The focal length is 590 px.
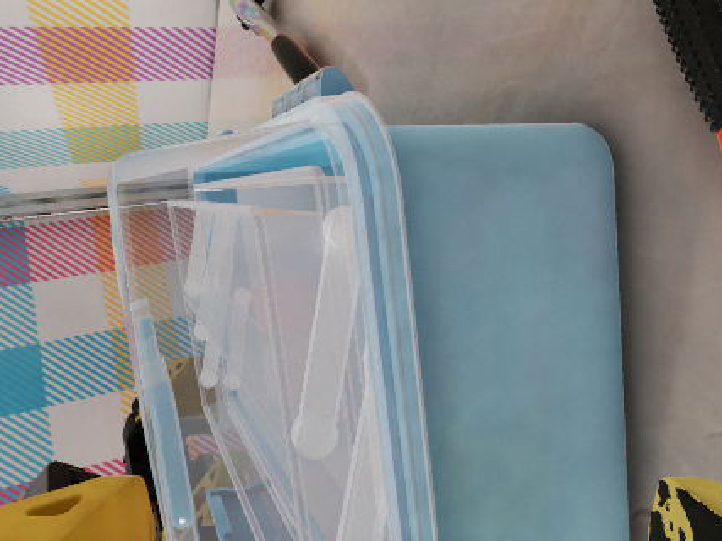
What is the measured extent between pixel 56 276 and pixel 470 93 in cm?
80.0

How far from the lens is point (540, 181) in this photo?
13.7 cm

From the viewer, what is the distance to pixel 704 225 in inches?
5.04

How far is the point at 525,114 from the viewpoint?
6.99 inches

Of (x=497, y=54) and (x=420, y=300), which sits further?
(x=497, y=54)

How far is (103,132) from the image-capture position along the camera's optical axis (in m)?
0.760

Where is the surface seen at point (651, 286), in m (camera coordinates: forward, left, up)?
(0.144, -0.072, -0.004)

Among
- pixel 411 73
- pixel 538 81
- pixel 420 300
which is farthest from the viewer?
pixel 411 73

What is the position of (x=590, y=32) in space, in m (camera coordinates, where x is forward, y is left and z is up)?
(0.148, -0.058, 0.060)

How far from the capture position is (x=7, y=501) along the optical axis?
742 mm

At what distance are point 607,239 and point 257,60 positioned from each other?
1.230 ft

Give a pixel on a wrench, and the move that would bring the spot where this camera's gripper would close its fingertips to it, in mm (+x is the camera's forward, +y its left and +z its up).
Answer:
[301, 70], offset (220, 37, 143)

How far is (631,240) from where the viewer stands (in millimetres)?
148

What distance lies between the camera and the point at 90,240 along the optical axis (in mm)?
876

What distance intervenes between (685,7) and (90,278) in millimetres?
876

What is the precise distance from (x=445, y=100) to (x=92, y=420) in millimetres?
747

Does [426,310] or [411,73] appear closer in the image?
[426,310]

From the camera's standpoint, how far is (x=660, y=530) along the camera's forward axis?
0.292 ft
